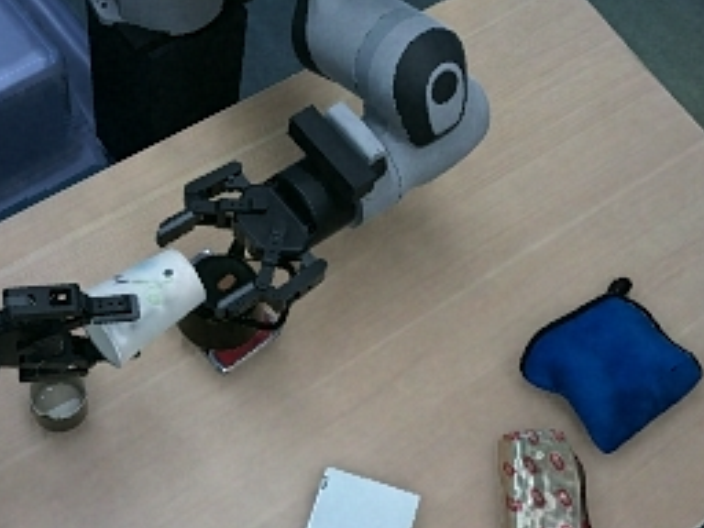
### how about the blue cloth pouch @ (617,361), is it farther than 0.6 m from the camera
True or false?
true

### Which of the gold snack package @ (548,460) and the white paper cup @ (155,290) is the camera farther from? Answer in a sentence.
The gold snack package is further.

### So how far away from us is pixel (589,48) in this picture in m? Answer in a sentence.
That's 1.57 m.

### Tell me how much more distant pixel (182,138) is than pixel (325,56). Measure in m. Tell me briefly.
0.28 m, approximately.

### Compute the depth of pixel (6,125) in camera coordinates. Measure in m. Answer in a sentence.
Pixel (6,125) sits about 1.43 m away.

### is pixel (53,144) further away than 0.8 m from cam
True or false?
true

### Camera distance of pixel (672,328) in m? Answer in a sentence.
It's roughly 1.39 m from the lens.

